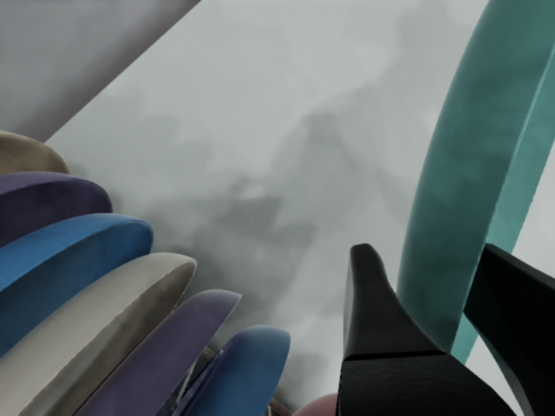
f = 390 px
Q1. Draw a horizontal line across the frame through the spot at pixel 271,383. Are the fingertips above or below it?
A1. In the frame, the fingertips are above the spot at pixel 271,383.

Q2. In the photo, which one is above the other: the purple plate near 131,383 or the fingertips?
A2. The fingertips appear above the purple plate near 131,383 in the photo.

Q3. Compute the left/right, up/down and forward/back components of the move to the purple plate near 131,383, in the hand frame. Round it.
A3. Expressed in the hand's own frame, the displacement to the purple plate near 131,383 is 10 centimetres left, 6 centimetres down and 1 centimetre forward.

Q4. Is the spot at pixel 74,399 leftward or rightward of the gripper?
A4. To reach the spot at pixel 74,399, the hand has to go left.

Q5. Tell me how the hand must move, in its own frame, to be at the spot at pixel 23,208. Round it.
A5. Using the gripper's own axes, the move from the fingertips to the spot at pixel 23,208 is 18 centimetres left, 3 centimetres down and 10 centimetres forward.

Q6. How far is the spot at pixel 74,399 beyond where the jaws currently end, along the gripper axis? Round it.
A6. In the pointing direction, the distance still to close between the jaws and the spot at pixel 74,399 is 10 centimetres.

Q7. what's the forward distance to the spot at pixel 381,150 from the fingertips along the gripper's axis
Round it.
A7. In the pointing direction, the distance still to close between the jaws and the spot at pixel 381,150 is 25 centimetres.

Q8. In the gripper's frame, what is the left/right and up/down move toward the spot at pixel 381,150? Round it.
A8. To center the spot at pixel 381,150 on the tool axis, the gripper moves 6 centimetres right and 4 centimetres down.

